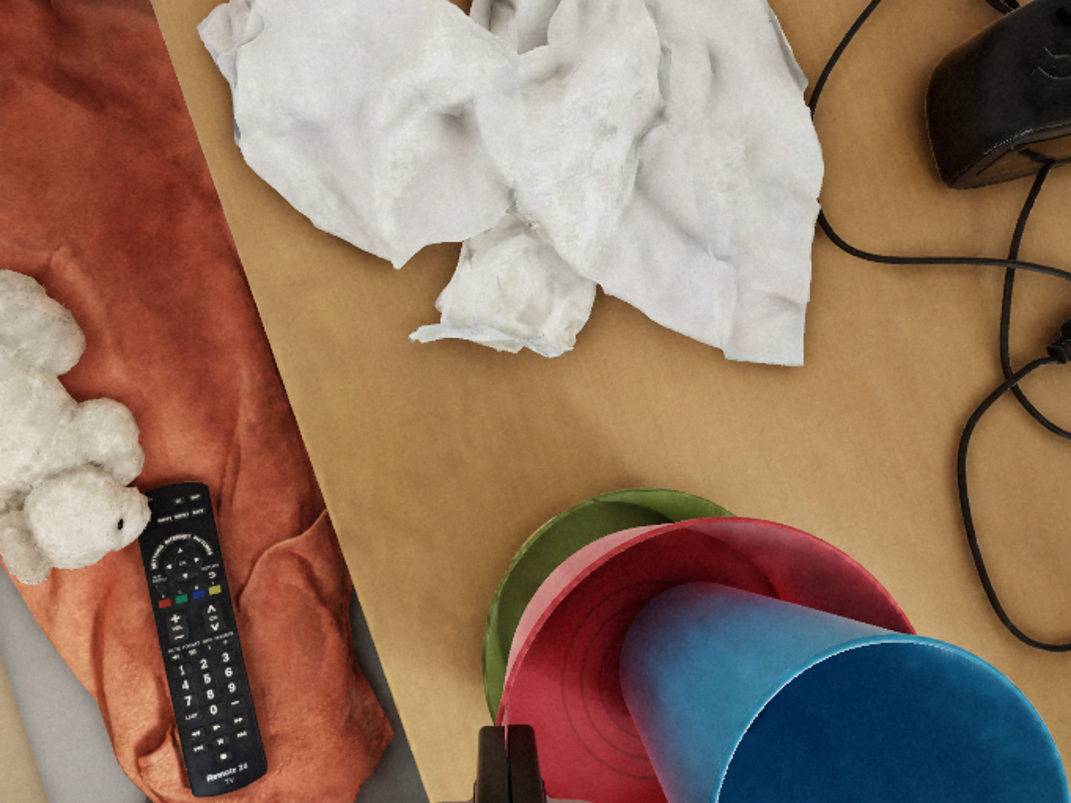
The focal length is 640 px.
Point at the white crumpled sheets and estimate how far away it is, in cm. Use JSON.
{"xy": [702, 107], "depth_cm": 28.3}
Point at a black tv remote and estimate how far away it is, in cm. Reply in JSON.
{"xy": [200, 596], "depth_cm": 44.1}
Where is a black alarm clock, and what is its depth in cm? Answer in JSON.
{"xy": [1056, 87], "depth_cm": 26.2}
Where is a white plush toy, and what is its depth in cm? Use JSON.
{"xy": [8, 415], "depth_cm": 36.7}
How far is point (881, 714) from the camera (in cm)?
16.8
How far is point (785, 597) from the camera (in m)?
0.21
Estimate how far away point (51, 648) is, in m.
0.46
